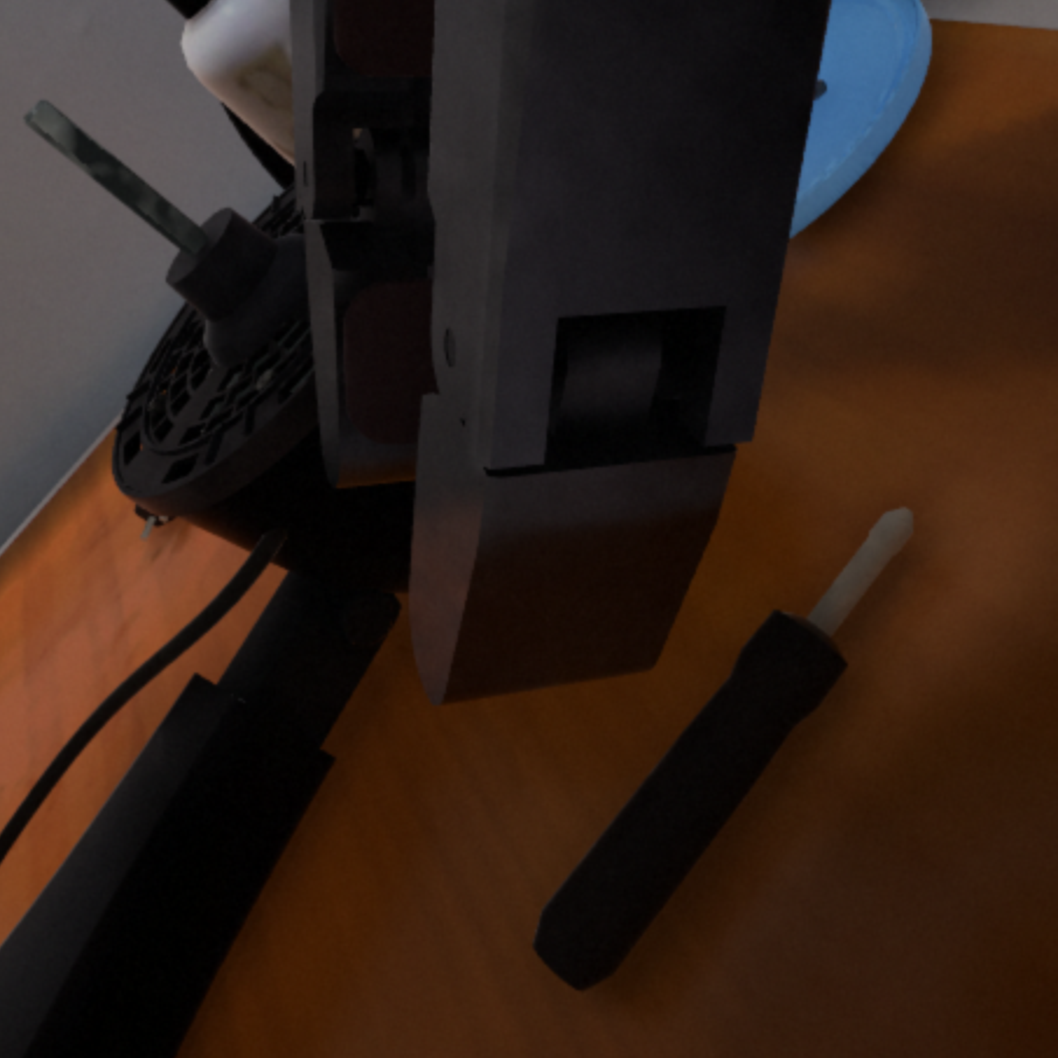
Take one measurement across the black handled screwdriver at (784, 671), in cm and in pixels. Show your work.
Actual size: about 11.1 cm
Endpoints: (554, 973), (909, 509)
Size in the image = sqrt((909 - 554)^2 + (973 - 509)^2) = 584 px
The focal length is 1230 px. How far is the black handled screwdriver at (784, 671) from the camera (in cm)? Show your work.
Distance = focal length * actual size / size in the image = 1230 * 11.1 / 584 = 23.4 cm
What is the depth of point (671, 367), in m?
0.155
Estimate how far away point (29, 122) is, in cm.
29.7
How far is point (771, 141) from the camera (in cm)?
13.2
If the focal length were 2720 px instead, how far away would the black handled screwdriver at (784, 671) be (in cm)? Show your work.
Distance = focal length * actual size / size in the image = 2720 * 11.1 / 584 = 51.7 cm
